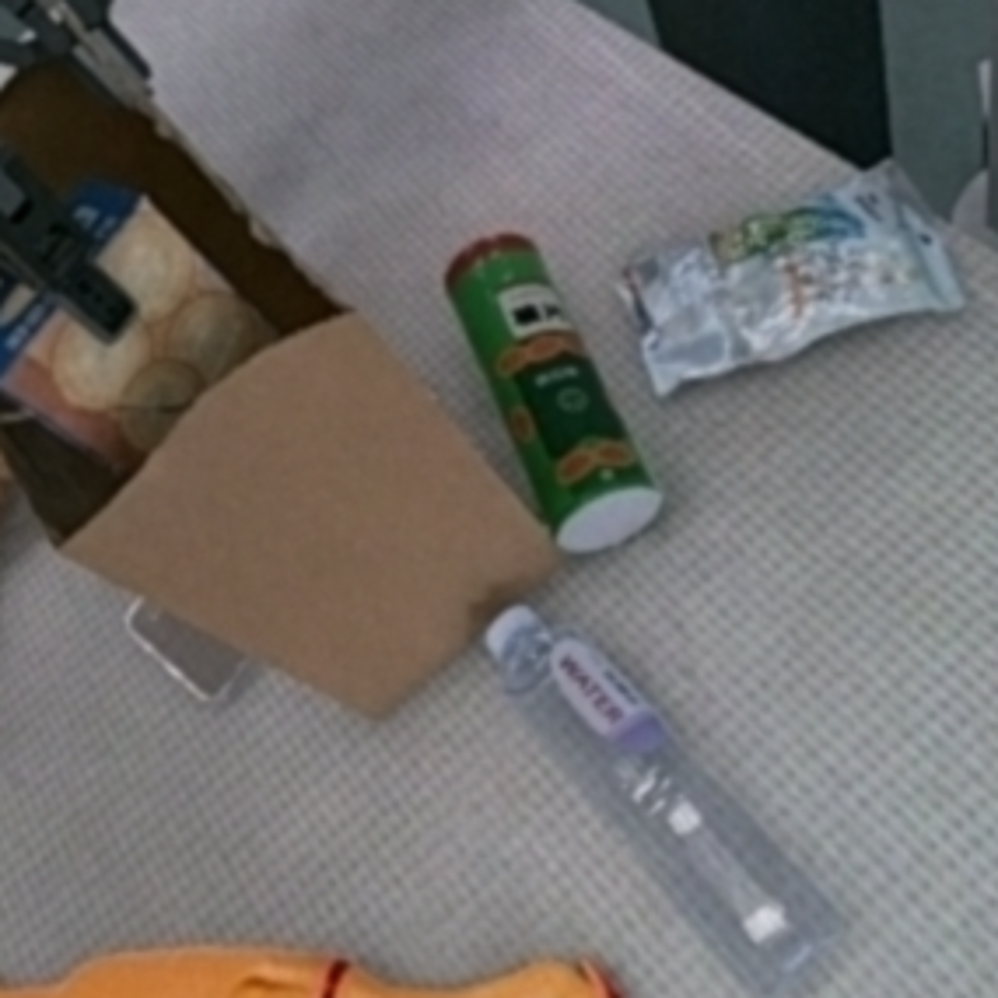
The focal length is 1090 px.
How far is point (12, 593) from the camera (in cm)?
80.1
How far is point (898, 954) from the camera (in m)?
0.512
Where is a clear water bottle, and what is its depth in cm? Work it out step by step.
Location: (730, 894)
Opposite edges: (511, 640), (810, 969)
Span in the image = sqrt((810 - 511)^2 + (969 - 640)^2) = 445 px
True span ≈ 21.1 cm
Distance from the camera = focal length * true span / span in the image = 1090 * 21.1 / 445 = 51.7 cm
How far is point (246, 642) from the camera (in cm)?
52.4
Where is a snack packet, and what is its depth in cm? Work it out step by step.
Location: (793, 267)
Opposite edges: (644, 339), (941, 227)
Span in the image = sqrt((941 - 644)^2 + (339 - 227)^2) = 317 px
True span ≈ 18.8 cm
Distance from the camera = focal length * true span / span in the image = 1090 * 18.8 / 317 = 64.6 cm
